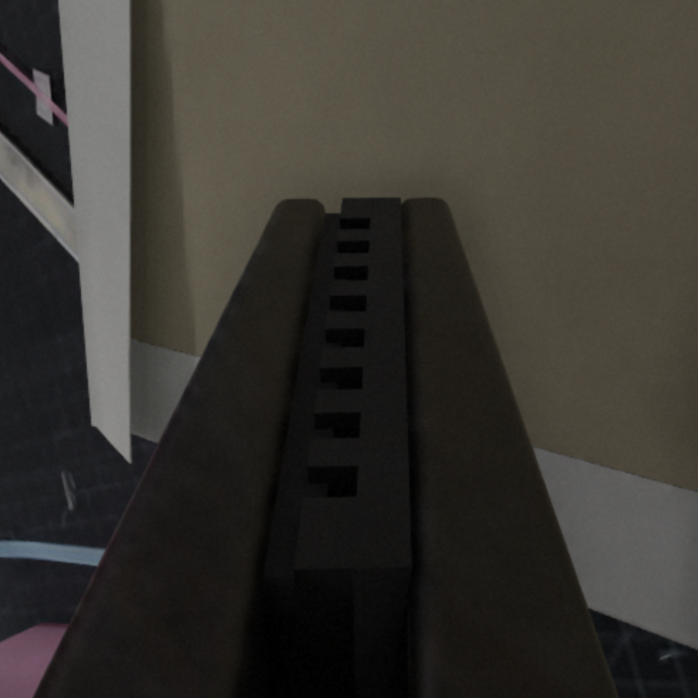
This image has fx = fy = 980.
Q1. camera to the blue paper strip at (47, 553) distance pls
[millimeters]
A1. 356 millimeters

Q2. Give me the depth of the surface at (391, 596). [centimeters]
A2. 3 centimeters

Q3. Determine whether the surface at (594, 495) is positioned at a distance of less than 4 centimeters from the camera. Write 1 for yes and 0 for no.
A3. 0

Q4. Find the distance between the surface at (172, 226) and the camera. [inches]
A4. 5 inches

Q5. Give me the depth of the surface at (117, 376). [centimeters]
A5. 12 centimeters

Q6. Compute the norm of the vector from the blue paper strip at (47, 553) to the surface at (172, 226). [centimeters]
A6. 27 centimeters

